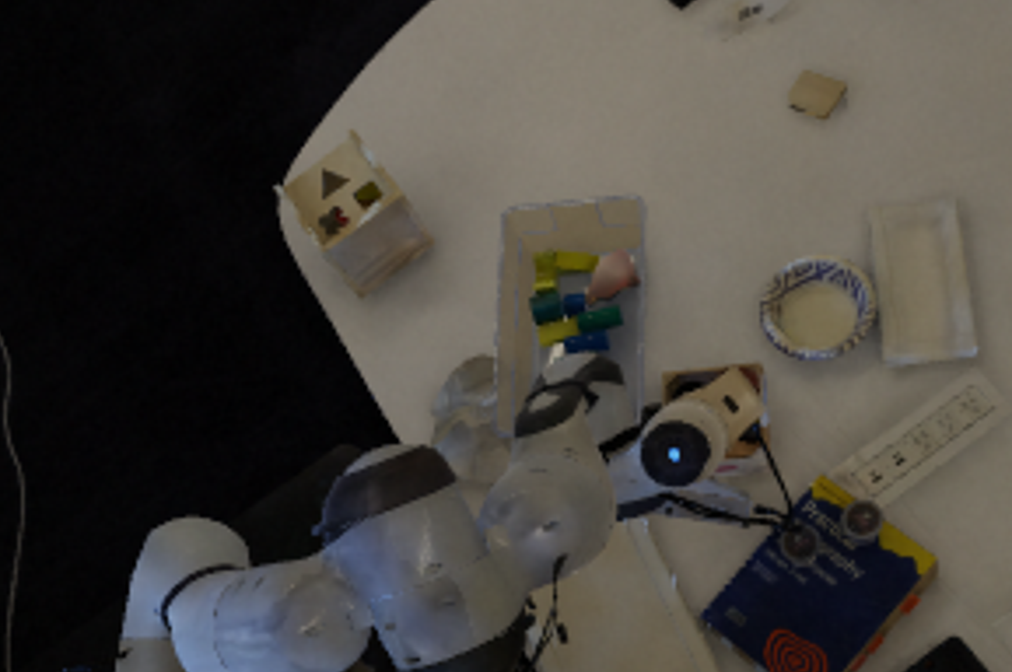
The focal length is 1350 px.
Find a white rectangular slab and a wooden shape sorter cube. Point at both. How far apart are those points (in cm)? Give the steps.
White rectangular slab: pixel (922, 246), depth: about 179.8 cm
Wooden shape sorter cube: pixel (320, 190), depth: about 189.6 cm
Difference in the image plane: about 82.9 cm
Depth difference = 189.6 - 179.8 = 9.8 cm
Straight-line distance = sqrt(difference in the image plane^2 + depth difference^2) = sqrt(82.9^2 + 9.8^2) = 83.5 cm
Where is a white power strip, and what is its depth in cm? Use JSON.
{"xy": [954, 428], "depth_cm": 173.2}
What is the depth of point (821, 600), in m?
1.66
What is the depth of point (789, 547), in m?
1.64
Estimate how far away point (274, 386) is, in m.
2.85
